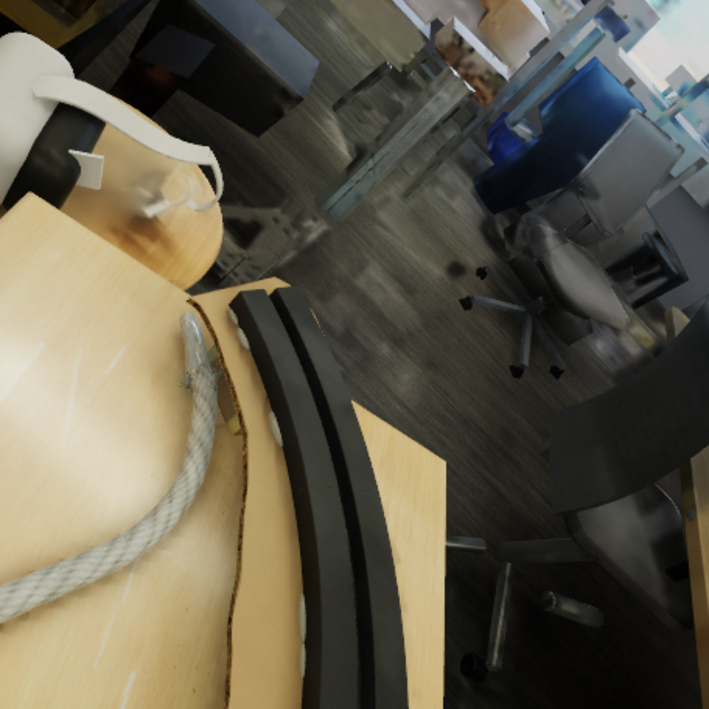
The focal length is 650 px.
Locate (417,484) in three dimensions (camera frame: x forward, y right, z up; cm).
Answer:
(61.8, 5.9, -12.2)

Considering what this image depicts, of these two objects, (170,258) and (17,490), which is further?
(170,258)

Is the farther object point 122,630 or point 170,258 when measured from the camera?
point 170,258

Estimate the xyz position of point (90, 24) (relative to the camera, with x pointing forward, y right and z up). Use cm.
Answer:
(101.7, -41.5, 52.0)

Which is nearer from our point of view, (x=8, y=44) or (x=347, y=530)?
(x=347, y=530)

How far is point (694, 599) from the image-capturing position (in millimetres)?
1291

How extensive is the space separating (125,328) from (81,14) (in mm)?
815

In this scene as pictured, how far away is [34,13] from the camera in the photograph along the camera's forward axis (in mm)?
1014

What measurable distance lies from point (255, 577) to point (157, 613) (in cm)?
6.5

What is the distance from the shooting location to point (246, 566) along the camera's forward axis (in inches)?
15.26

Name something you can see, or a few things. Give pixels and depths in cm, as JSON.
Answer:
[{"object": "white rope", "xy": [132, 544], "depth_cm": 38.8}, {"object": "white vr headset", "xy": [13, 122], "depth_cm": 52.9}]

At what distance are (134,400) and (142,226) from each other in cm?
29.9

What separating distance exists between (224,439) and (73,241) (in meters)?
0.196

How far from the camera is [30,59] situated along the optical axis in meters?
0.583

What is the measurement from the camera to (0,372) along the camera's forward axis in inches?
16.27

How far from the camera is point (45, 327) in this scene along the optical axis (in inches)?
17.81

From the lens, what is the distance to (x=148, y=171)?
2.487 feet

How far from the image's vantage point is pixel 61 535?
38.3cm
